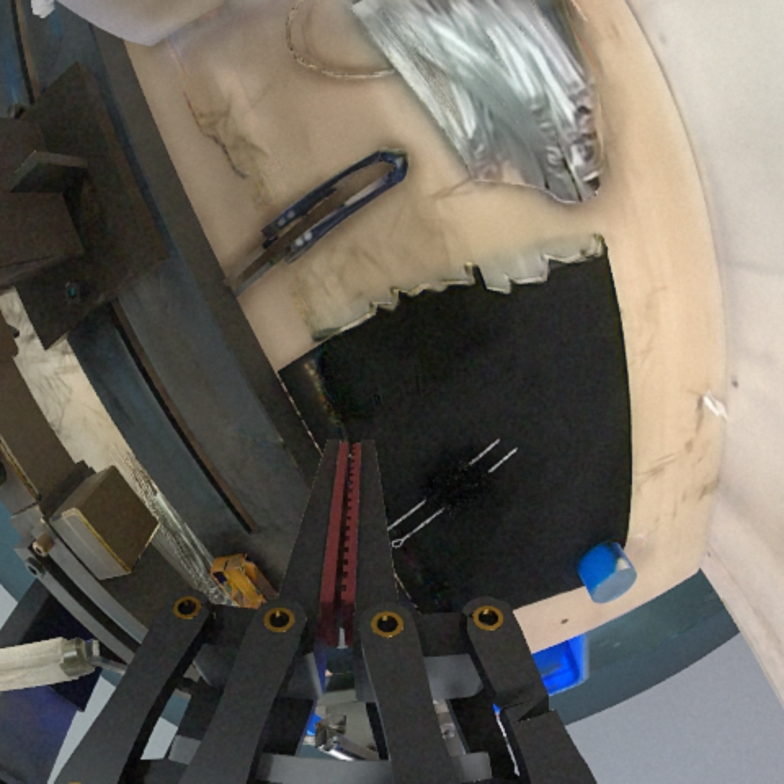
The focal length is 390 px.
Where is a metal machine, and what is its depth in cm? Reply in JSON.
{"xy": [66, 187], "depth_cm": 14.0}
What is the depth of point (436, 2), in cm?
13.8
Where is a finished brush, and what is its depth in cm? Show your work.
Location: (458, 503)
Edge pixels: (447, 511), (517, 447)
Apparent span = sqrt((517 - 447)^2 + (511 - 447)^2) = 95 px
Actual span: about 6.5 cm
Distance = focal length * actual span / apparent span = 390 * 6.5 / 95 = 26.7 cm
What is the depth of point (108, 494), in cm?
10.5
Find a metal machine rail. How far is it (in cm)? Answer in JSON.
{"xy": [59, 544], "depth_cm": 9.4}
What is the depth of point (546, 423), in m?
0.256
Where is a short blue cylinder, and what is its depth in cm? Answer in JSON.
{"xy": [600, 565], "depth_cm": 28.7}
